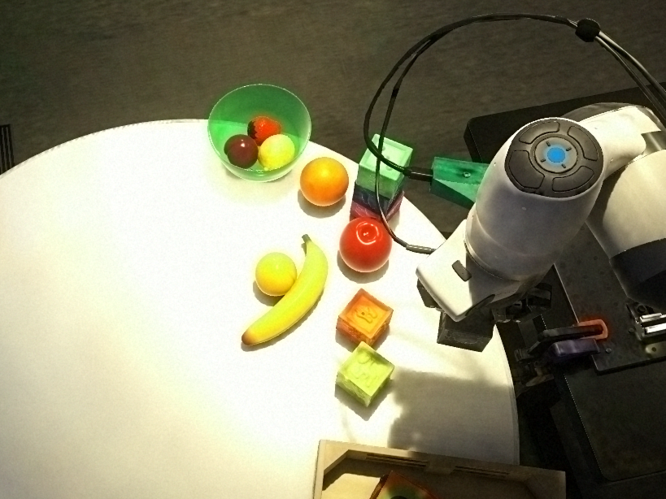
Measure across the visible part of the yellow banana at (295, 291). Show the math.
Real size ≈ 15.4 cm
Endpoints: (265, 341), (321, 249)
Apparent size = sqrt((321 - 265)^2 + (341 - 249)^2) = 108 px
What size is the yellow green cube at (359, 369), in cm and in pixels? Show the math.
Real size ≈ 6.2 cm
Endpoints: (346, 359), (382, 387)
Apparent size = sqrt((382 - 346)^2 + (387 - 359)^2) = 46 px
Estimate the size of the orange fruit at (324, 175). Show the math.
Real size ≈ 7.0 cm
Endpoints: (324, 156), (324, 205)
Apparent size = 205 - 156 = 49 px
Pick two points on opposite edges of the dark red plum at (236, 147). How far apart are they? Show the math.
Real size ≈ 5.4 cm
Endpoints: (225, 142), (257, 158)
Apparent size = sqrt((257 - 225)^2 + (158 - 142)^2) = 36 px
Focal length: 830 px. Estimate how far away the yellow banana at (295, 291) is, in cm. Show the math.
Depth = focal length * real size / apparent size = 830 * 15.4 / 108 = 118.4 cm
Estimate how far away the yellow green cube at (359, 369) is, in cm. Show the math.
Depth = focal length * real size / apparent size = 830 * 6.2 / 46 = 111.9 cm
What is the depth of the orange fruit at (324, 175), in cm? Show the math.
Depth = focal length * real size / apparent size = 830 * 7.0 / 49 = 118.6 cm
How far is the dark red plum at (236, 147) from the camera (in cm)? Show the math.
Depth = focal length * real size / apparent size = 830 * 5.4 / 36 = 124.5 cm
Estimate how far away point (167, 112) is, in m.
2.593
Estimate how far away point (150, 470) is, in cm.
106.7
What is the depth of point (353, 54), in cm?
267.2
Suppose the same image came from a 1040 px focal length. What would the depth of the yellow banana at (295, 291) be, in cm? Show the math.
Depth = focal length * real size / apparent size = 1040 * 15.4 / 108 = 148.3 cm
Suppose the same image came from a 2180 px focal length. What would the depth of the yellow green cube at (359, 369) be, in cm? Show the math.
Depth = focal length * real size / apparent size = 2180 * 6.2 / 46 = 293.8 cm
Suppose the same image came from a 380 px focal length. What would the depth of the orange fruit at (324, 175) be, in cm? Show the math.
Depth = focal length * real size / apparent size = 380 * 7.0 / 49 = 54.3 cm
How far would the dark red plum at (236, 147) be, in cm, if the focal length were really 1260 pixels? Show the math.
Depth = focal length * real size / apparent size = 1260 * 5.4 / 36 = 189.0 cm
